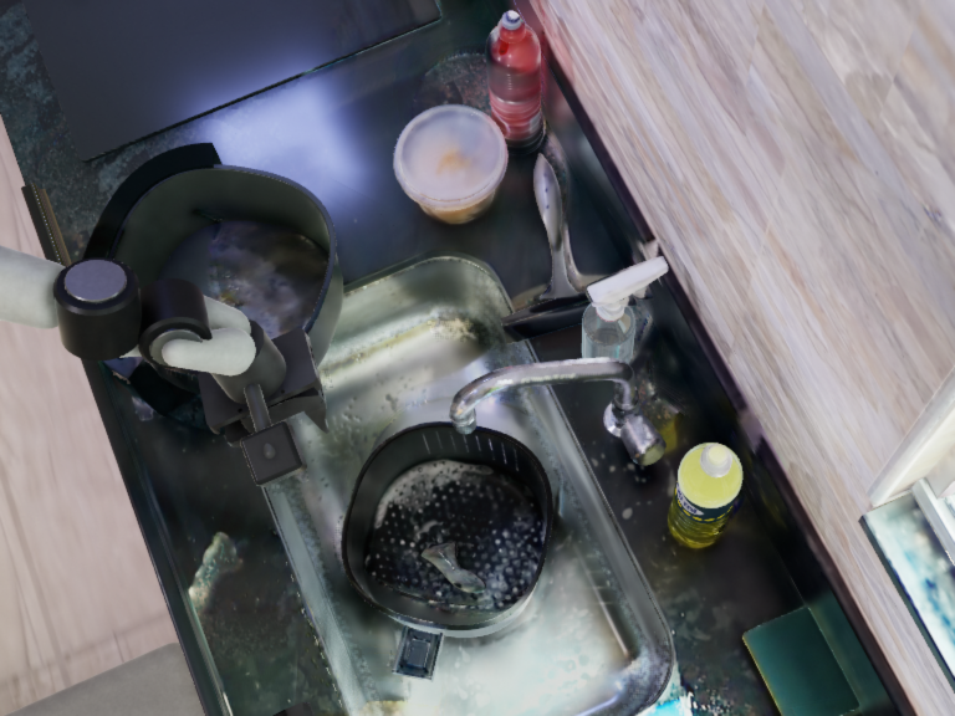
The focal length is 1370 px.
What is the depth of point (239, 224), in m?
1.487
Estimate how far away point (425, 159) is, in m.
1.441
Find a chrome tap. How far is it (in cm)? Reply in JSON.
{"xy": [626, 399], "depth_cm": 130.0}
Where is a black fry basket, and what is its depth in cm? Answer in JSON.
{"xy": [443, 482], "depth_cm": 154.0}
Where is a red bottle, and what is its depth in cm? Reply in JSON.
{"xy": [520, 66], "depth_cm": 136.6}
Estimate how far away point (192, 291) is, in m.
1.093
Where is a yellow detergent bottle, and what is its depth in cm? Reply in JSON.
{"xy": [695, 502], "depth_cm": 119.1}
